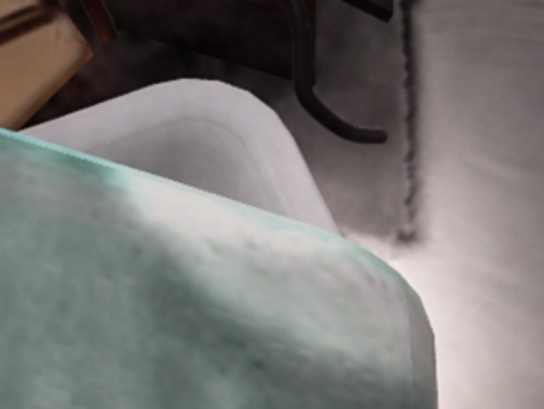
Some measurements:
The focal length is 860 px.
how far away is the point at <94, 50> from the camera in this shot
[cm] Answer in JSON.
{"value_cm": 41.3}

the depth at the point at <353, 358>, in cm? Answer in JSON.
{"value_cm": 9.2}

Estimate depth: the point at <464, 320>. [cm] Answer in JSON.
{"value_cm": 34.9}

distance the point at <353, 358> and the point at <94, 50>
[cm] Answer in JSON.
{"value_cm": 34.7}

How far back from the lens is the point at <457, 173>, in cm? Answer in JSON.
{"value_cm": 37.8}

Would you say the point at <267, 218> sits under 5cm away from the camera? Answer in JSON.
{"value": false}

